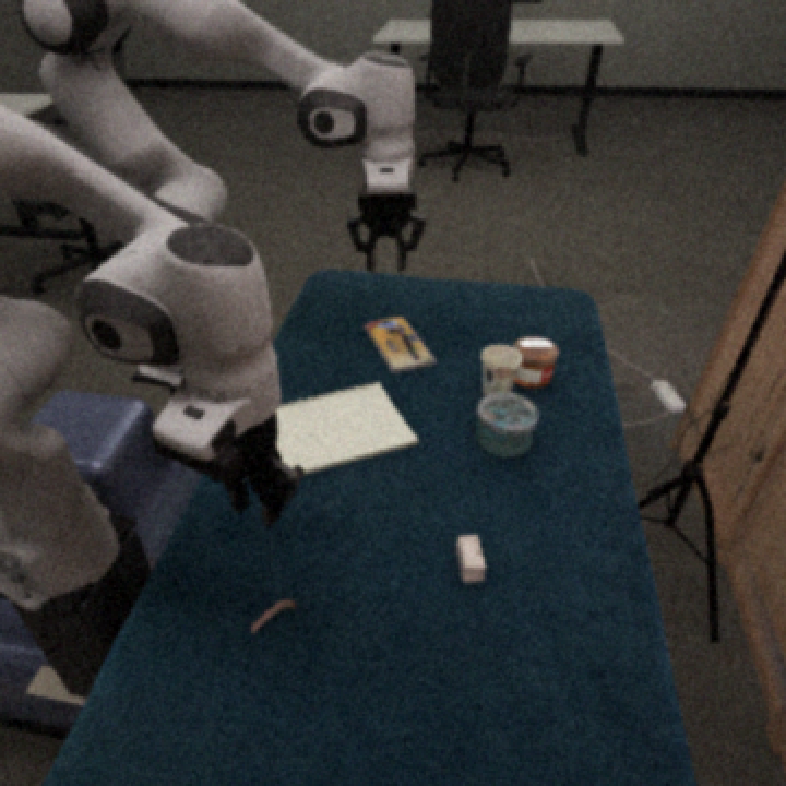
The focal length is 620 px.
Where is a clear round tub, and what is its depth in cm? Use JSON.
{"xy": [492, 439], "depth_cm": 105.8}
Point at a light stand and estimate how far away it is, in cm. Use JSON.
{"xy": [695, 466], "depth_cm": 151.0}
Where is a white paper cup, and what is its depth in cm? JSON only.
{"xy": [501, 363], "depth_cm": 120.5}
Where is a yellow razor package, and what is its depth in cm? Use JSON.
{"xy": [396, 335], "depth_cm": 136.8}
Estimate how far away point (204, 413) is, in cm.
56.4
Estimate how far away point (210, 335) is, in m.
0.52
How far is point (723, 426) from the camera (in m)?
1.75
